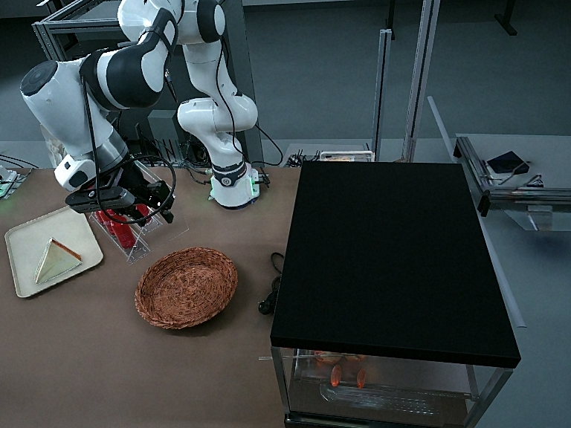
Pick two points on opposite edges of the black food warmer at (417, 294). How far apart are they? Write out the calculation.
Actual size ≈ 35.6 cm
Opposite edges: (277, 294), (501, 294)
Apparent size = 501 − 277 = 224 px
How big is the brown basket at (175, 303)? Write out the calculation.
Actual size ≈ 29.0 cm
Opposite edges: (139, 312), (234, 265)
Apparent size = √((234 − 139)² + (312 − 265)²) = 106 px
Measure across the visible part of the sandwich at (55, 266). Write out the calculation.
Actual size ≈ 12.0 cm
Opposite edges: (47, 280), (67, 247)
Apparent size = √((67 − 47)² + (280 − 247)²) = 39 px
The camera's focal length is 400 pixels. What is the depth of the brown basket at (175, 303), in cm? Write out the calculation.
Depth = focal length × actual size ÷ apparent size = 400 × 29.0 ÷ 106 = 109.4 cm
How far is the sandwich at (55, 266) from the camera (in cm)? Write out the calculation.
Depth = focal length × actual size ÷ apparent size = 400 × 12.0 ÷ 39 = 123.1 cm
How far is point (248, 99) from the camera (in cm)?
124.9
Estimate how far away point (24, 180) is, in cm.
172.7
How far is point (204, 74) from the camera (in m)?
1.136
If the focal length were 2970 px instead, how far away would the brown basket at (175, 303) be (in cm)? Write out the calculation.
Depth = focal length × actual size ÷ apparent size = 2970 × 29.0 ÷ 106 = 812.5 cm
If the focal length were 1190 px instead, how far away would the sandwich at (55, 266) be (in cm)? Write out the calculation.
Depth = focal length × actual size ÷ apparent size = 1190 × 12.0 ÷ 39 = 366.2 cm
